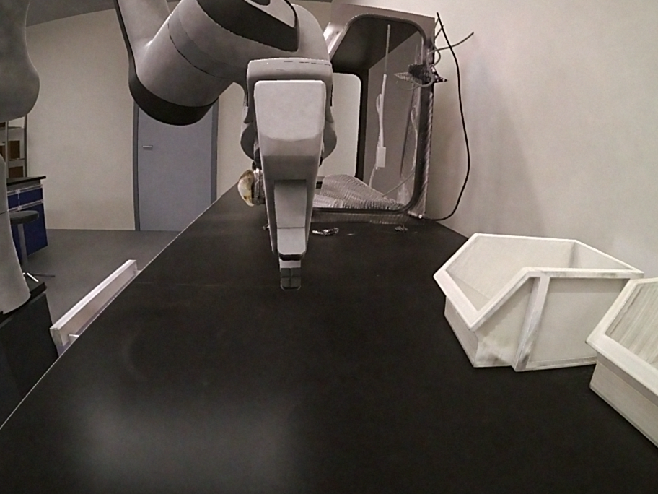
the spot at (363, 102) vs the white bin at pixel (516, 313) farther = The spot at (363, 102)
Euclidean the spot at (377, 475)–the white bin at pixel (516, 313) = 21.6 centimetres
depth to the spot at (302, 267) = 66.1 centimetres
depth order the spot at (123, 9) vs the spot at (377, 475) - farther = The spot at (123, 9)
measured distance the spot at (587, 476) to the spot at (510, 308) = 18.4 centimetres
closer to camera (the spot at (587, 476) vs the spot at (510, 308)) = The spot at (587, 476)
lens-to-spot at (382, 370) distance = 35.6 centimetres
